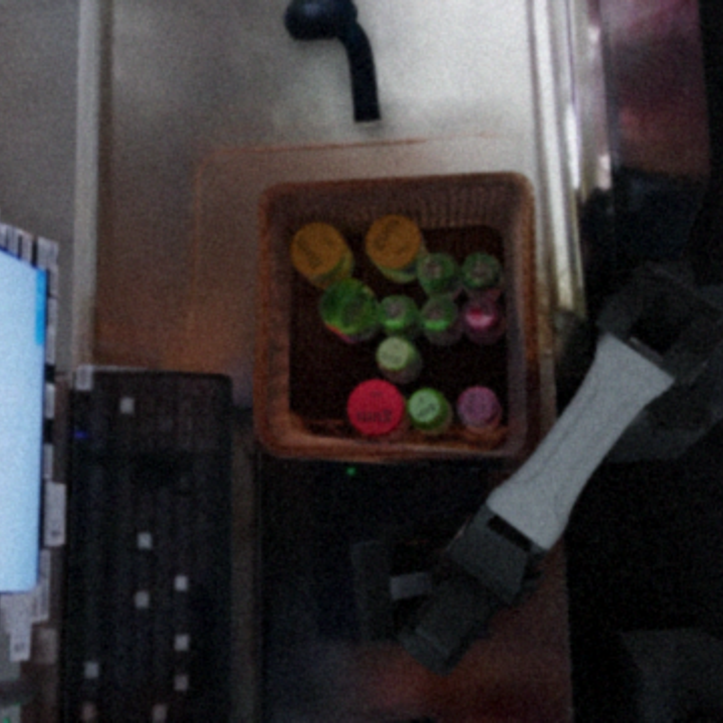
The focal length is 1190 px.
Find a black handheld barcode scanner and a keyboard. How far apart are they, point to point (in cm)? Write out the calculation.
Black handheld barcode scanner: at (344, 25), depth ≈ 148.8 cm
Keyboard: at (157, 577), depth ≈ 121.0 cm
Offset in the image plane ≈ 66.9 cm
Depth offset = 148.8 − 121.0 = 27.8 cm
Total distance = √(offset in the image plane² + depth offset²) = √(66.9² + 27.8²) = 72.4 cm
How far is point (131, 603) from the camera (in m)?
1.205
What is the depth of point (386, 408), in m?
1.341
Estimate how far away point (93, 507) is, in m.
1.219
